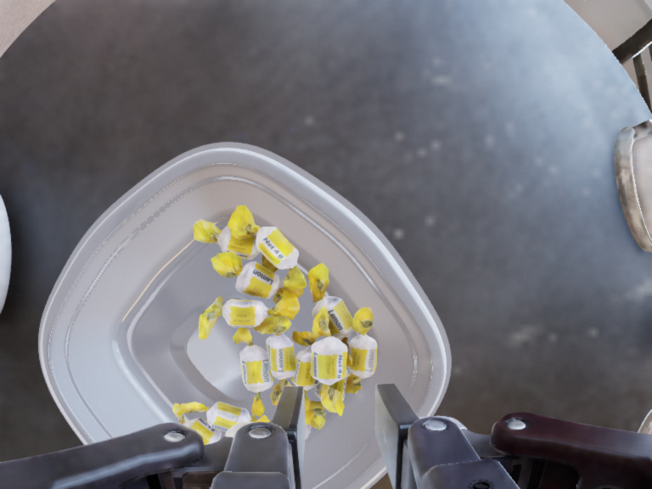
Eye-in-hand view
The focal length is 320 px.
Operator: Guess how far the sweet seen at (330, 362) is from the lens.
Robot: about 5.8 in
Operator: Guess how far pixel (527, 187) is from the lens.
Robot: about 8.2 in
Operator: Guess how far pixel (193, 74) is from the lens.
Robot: about 7.1 in
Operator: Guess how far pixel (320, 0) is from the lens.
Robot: about 7.9 in
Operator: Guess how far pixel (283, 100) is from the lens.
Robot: about 7.3 in
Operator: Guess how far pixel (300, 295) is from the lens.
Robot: about 6.6 in
